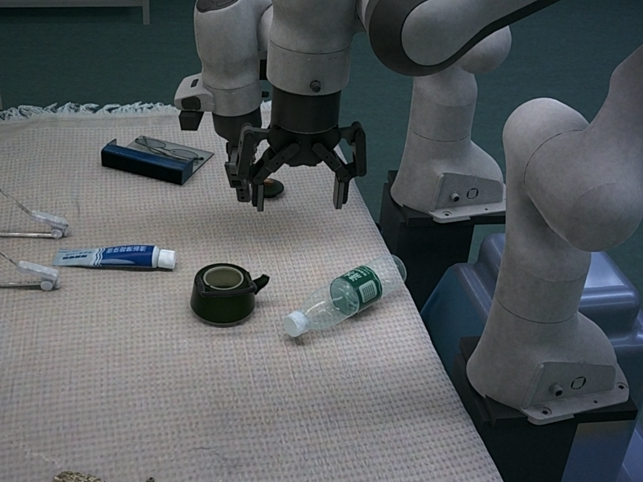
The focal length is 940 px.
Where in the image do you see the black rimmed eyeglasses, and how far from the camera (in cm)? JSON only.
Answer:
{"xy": [143, 142], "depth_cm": 180.4}

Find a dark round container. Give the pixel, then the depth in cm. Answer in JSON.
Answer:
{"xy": [219, 295], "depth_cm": 132.3}

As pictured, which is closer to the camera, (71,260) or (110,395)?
(110,395)

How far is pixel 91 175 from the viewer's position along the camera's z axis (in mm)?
1729

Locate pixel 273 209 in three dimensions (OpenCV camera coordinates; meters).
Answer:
(-0.086, -0.057, 1.676)

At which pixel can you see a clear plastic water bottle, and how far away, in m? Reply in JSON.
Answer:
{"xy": [356, 282], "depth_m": 1.404}

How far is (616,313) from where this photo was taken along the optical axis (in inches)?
58.36

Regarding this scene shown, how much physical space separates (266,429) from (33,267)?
17.92 inches

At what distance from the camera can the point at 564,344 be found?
122.9 cm

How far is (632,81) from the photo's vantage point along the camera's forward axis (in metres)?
1.06

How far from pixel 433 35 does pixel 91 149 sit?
3.584ft

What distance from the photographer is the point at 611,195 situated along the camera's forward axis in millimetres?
1025

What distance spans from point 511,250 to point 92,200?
2.629 ft

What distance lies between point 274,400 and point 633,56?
628 mm

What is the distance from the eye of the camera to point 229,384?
50.58 inches

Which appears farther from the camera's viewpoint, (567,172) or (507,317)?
(507,317)

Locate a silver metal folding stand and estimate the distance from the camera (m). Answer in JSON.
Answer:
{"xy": [37, 269], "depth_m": 1.408}

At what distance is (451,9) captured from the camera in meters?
0.86

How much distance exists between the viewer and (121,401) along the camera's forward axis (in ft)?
4.08

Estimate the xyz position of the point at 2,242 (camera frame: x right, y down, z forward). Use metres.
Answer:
(-0.520, 0.002, 1.530)

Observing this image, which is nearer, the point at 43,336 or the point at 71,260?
the point at 43,336
